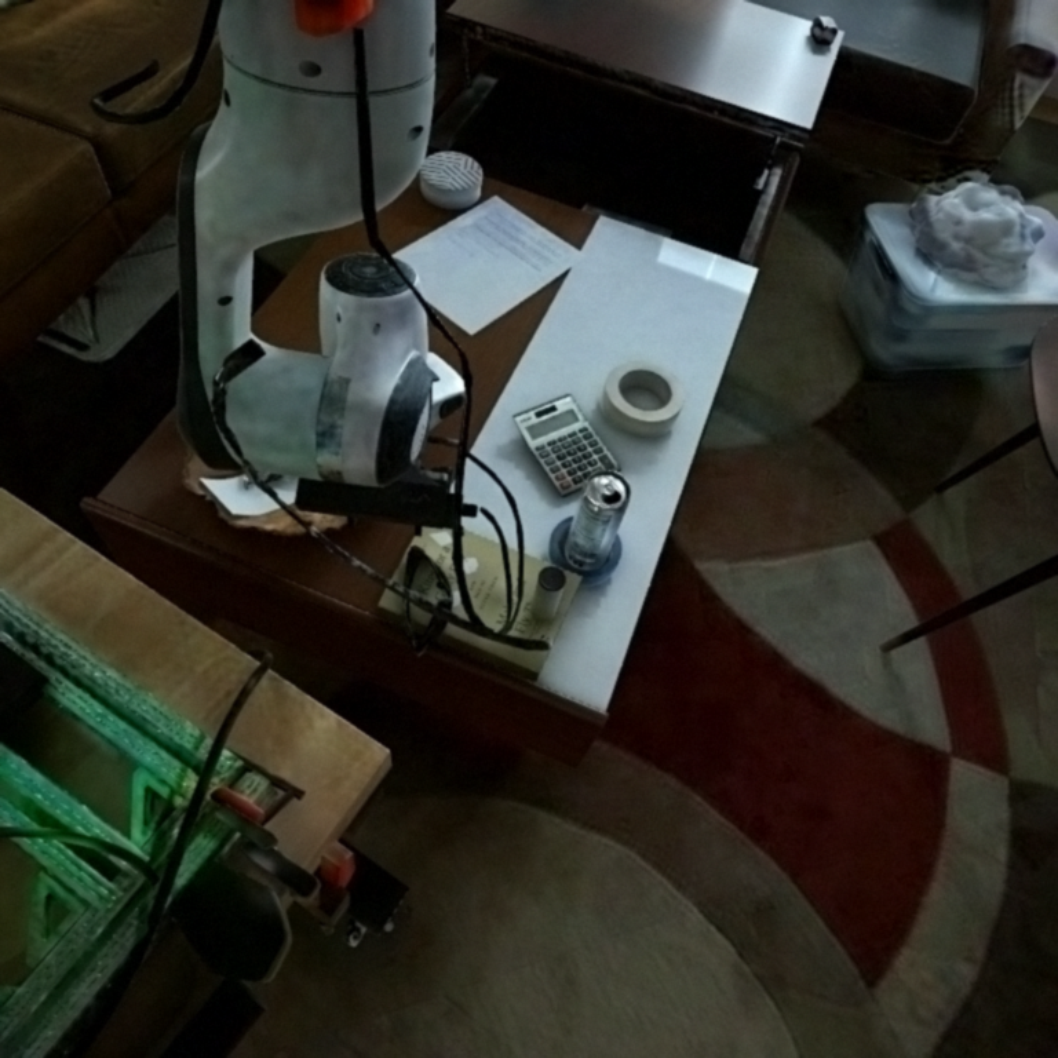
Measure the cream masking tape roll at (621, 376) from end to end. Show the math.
Real span ≈ 11.5 cm
Endpoints: (604, 384), (678, 413)
Apparent span = √((678 - 604)² + (413 - 384)²) = 79 px
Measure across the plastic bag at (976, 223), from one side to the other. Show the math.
Real span ≈ 22.4 cm
Endpoints: (964, 279), (986, 182)
Apparent span = √((986 - 964)² + (279 - 182)²) = 99 px
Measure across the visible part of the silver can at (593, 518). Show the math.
Real span ≈ 5.6 cm
Endpoints: (574, 513), (619, 526)
Apparent span = √((619 - 574)² + (526 - 513)²) = 47 px
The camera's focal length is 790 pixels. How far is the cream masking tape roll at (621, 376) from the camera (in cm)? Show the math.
Depth = focal length × real span / apparent span = 790 × 11.5 / 79 = 115.0 cm
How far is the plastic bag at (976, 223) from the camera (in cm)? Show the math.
Depth = focal length × real span / apparent span = 790 × 22.4 / 99 = 178.7 cm
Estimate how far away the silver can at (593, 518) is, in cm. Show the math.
Depth = focal length × real span / apparent span = 790 × 5.6 / 47 = 94.1 cm
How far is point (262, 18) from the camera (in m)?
0.362
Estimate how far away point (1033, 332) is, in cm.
179.0
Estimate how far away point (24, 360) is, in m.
1.600
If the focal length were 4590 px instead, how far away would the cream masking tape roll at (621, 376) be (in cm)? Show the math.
Depth = focal length × real span / apparent span = 4590 × 11.5 / 79 = 668.2 cm
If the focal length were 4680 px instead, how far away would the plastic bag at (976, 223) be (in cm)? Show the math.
Depth = focal length × real span / apparent span = 4680 × 22.4 / 99 = 1058.9 cm
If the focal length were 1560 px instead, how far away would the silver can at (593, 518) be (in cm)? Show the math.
Depth = focal length × real span / apparent span = 1560 × 5.6 / 47 = 185.9 cm
